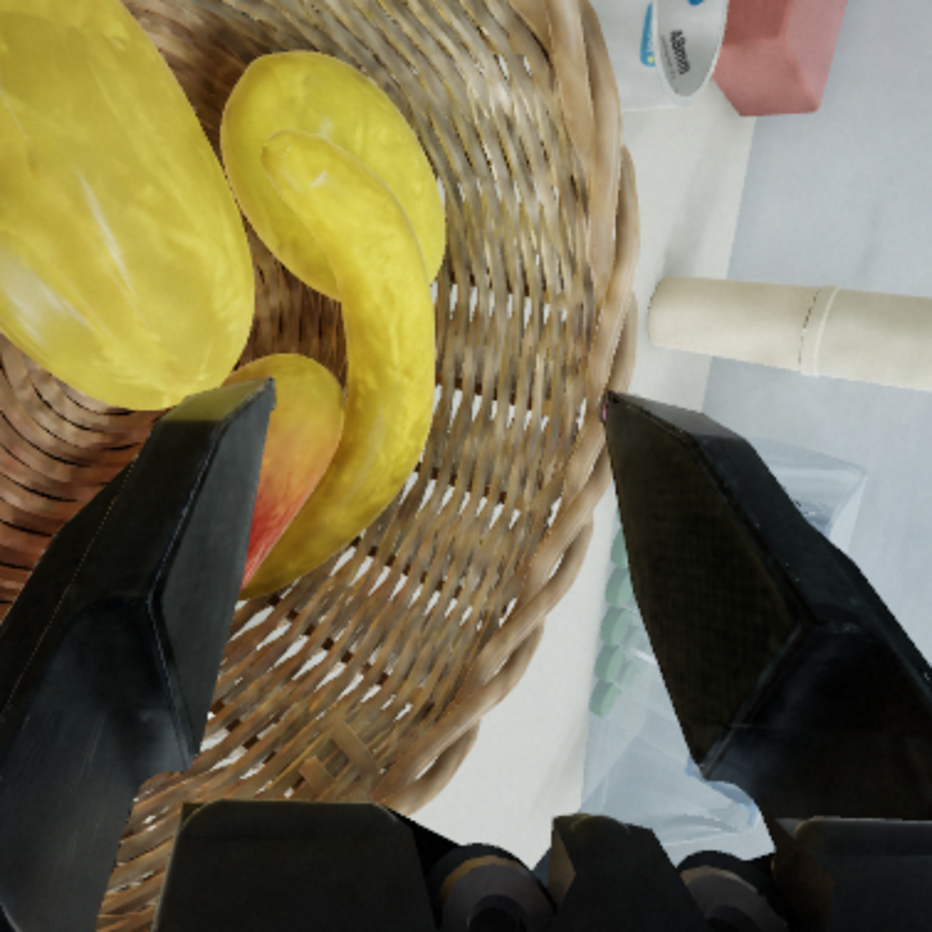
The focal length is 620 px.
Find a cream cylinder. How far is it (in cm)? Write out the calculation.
Position in the image: (772, 332)
Edge pixels: (723, 357), (737, 279)
Size in pixels = √((737 − 723)² + (357 − 279)²) = 79 px
Physical size ≈ 5.2 cm
Distance = focal length × physical size ÷ size in pixels = 620 × 5.2 ÷ 79 = 40.8 cm
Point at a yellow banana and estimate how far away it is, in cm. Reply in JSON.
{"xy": [386, 441], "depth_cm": 17.9}
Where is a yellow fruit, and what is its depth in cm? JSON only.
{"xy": [80, 270], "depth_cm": 10.8}
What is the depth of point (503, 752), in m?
0.434
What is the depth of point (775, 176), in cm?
53.0
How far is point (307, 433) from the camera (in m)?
0.170
